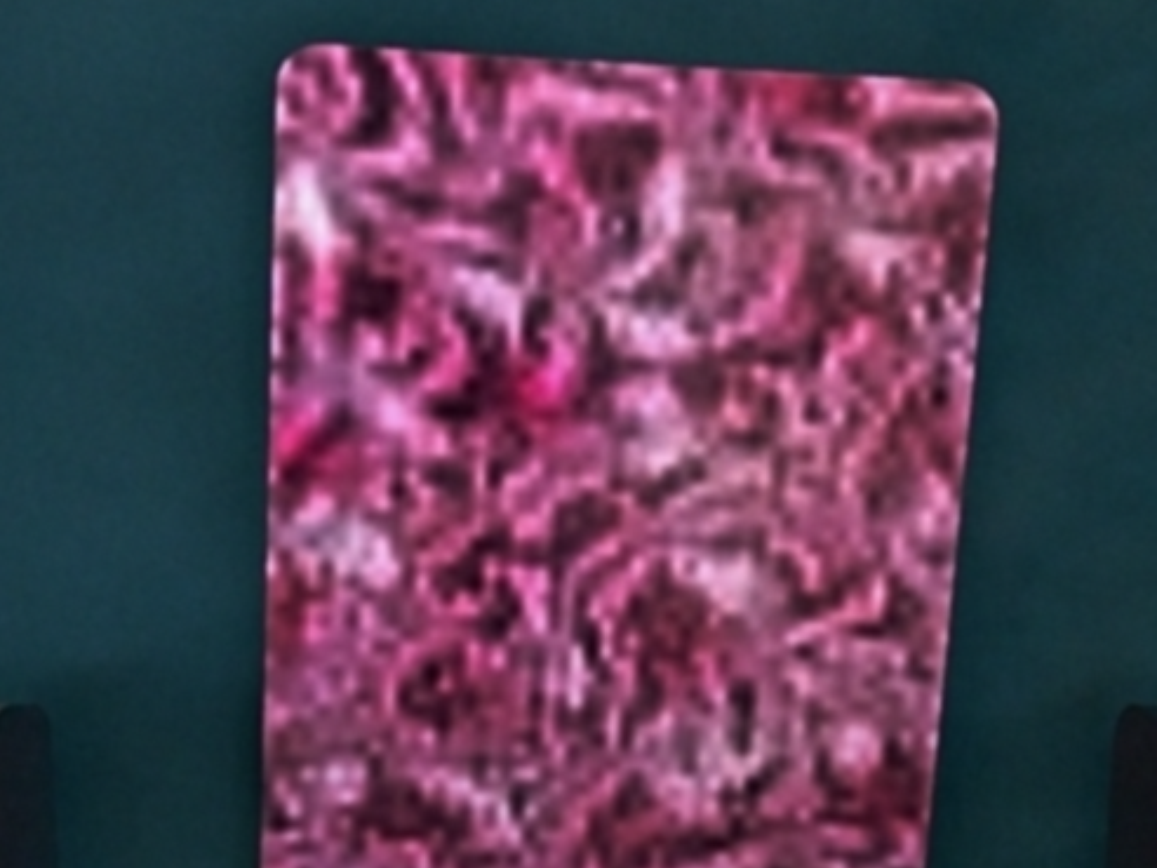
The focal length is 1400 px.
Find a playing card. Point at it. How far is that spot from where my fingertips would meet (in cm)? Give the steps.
Where the fingertips would meet: at (580, 798), depth: about 11.2 cm
Playing card: at (546, 608), depth: about 11.6 cm
Forward = object depth - fingertip depth = 11.6 - 11.2 = 0.4 cm
Right of the fingertips: about -0.3 cm
Down from the fingertips: about -1.5 cm
Total distance = sqrt(forward^2 + right^2 + down^2) = sqrt(0.4^2 + (-0.3)^2 + (-1.5)^2) = 1.6 cm
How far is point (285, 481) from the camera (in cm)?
11.1
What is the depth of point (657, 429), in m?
0.113
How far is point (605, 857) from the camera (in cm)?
12.0
